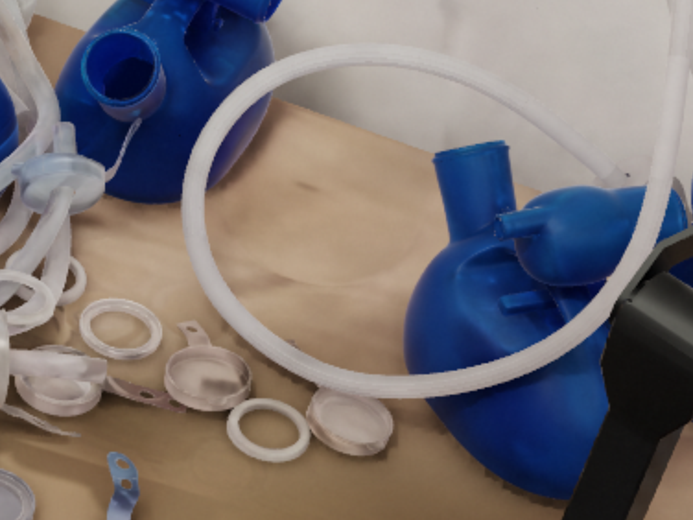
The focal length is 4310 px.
the spot at pixel [126, 32] z-depth (feet): 10.1
the spot at pixel [139, 211] depth (from camera) (feet): 10.4
the spot at pixel [692, 303] or the spot at pixel [257, 34] nearer camera: spot at pixel [692, 303]
the spot at pixel [387, 318] depth from viewpoint (feet): 10.3
the spot at pixel [410, 469] range from camera (feet): 9.9
camera depth of the spot at pixel [161, 144] (feet): 10.3
